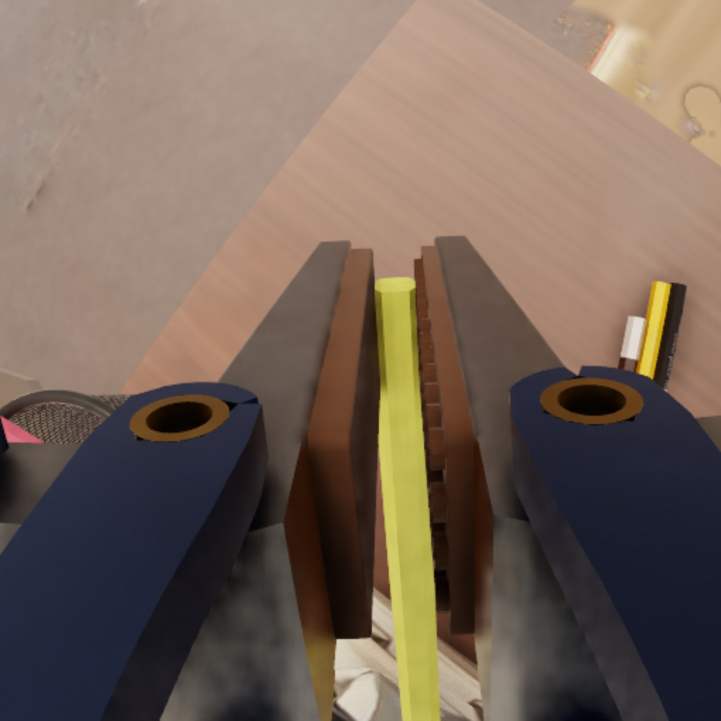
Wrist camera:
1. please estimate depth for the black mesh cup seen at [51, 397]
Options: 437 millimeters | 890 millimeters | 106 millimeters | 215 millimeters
215 millimeters
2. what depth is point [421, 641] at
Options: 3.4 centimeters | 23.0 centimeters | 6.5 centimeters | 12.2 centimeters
12.2 centimeters
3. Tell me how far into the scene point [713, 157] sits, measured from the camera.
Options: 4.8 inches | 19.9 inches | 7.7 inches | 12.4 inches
19.9 inches
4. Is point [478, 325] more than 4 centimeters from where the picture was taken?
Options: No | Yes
Yes
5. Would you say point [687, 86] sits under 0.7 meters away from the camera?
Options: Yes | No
Yes
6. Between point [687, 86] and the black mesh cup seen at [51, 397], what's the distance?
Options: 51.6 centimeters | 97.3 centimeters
51.6 centimeters
